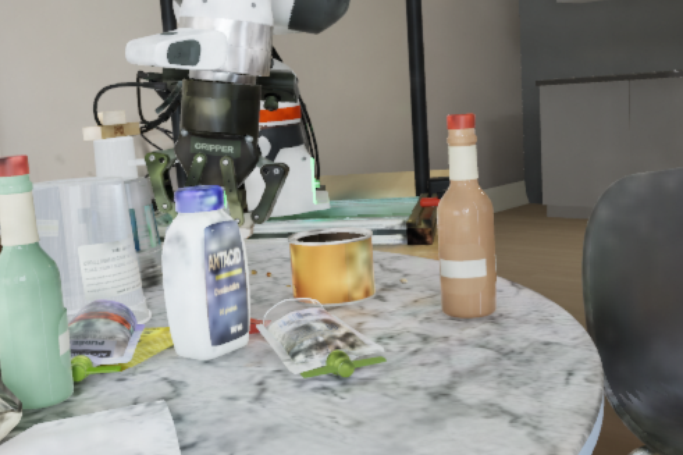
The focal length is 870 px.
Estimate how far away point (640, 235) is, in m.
1.317
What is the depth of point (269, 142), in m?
1.346
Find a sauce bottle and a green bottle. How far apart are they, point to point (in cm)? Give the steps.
Sauce bottle: pixel (463, 270), depth ≈ 75.4 cm
Green bottle: pixel (36, 384), depth ≈ 60.9 cm
Offset across the image ≈ 33.4 cm
Depth offset = 75.4 - 60.9 = 14.5 cm
Distance = sqrt(offset across the image^2 + depth offset^2) = sqrt(33.4^2 + 14.5^2) = 36.4 cm
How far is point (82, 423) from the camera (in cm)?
55.3
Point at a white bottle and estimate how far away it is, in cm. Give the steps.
Location: (210, 244)
Edges: (199, 212), (214, 358)
Span in pixels = sqrt((214 - 199)^2 + (358 - 212)^2) = 147 px
Physical span ≈ 11.8 cm
Depth = focal length * physical span / span in pixels = 870 * 11.8 / 147 = 69.8 cm
